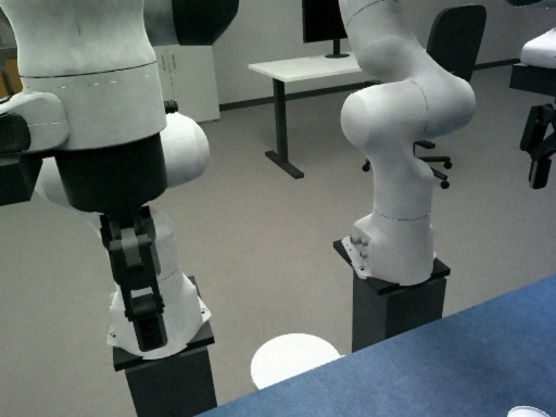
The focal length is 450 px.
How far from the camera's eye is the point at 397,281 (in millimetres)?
897

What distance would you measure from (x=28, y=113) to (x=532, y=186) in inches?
22.31

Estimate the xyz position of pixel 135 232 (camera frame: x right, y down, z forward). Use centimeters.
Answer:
(-10.3, 1.8, 32.4)

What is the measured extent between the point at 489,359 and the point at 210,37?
25.73 inches

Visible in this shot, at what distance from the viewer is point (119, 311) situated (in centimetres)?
74.9

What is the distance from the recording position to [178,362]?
776 millimetres

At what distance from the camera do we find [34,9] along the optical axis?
256 millimetres

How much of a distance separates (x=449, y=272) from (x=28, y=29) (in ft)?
2.85

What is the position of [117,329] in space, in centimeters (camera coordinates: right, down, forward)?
(-27.3, 20.6, 76.6)

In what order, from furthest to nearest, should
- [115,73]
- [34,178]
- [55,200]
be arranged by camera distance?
[55,200] > [34,178] > [115,73]

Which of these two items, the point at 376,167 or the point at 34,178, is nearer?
the point at 34,178

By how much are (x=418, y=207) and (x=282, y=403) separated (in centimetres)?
42.3

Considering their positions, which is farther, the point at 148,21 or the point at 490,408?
the point at 490,408

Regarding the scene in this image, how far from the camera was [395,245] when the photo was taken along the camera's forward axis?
877 mm

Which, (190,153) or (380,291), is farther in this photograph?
(380,291)

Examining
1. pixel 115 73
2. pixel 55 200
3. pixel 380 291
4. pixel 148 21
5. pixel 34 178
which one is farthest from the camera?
pixel 380 291

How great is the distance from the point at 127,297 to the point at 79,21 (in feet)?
0.57

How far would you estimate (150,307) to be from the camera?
310 mm

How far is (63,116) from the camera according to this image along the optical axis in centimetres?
27.7

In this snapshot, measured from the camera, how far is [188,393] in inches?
32.00

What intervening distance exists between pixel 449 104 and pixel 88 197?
0.65 meters

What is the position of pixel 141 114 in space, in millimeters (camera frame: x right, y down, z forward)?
(-90, -62, 297)

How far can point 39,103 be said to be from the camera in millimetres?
273
